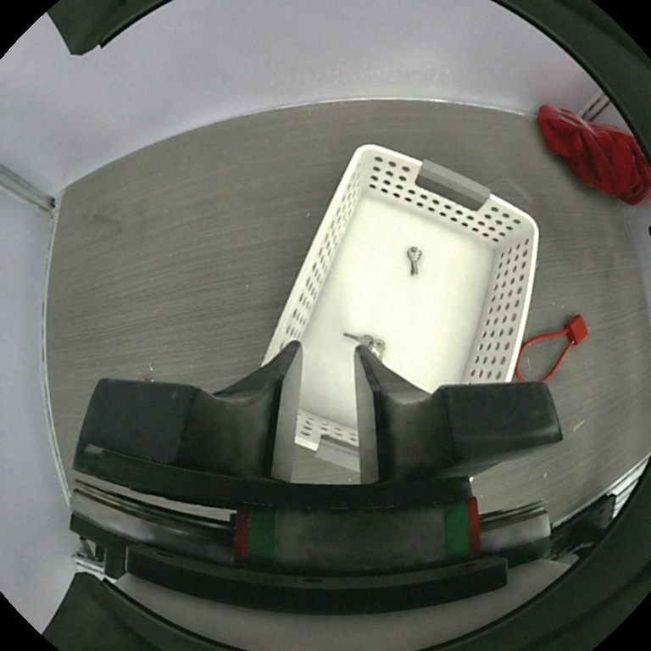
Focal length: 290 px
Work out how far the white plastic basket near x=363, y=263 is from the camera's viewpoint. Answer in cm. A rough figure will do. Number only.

32

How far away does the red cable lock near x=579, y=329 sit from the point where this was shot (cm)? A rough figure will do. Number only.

29

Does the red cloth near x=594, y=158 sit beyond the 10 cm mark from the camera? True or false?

true

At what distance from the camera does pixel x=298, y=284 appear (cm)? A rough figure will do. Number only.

24

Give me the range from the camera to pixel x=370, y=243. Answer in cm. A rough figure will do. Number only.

32

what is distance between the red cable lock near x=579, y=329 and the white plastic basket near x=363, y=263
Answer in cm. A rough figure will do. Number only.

32

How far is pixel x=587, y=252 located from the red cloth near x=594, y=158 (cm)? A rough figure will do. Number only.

16

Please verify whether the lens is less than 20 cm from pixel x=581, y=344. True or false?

false

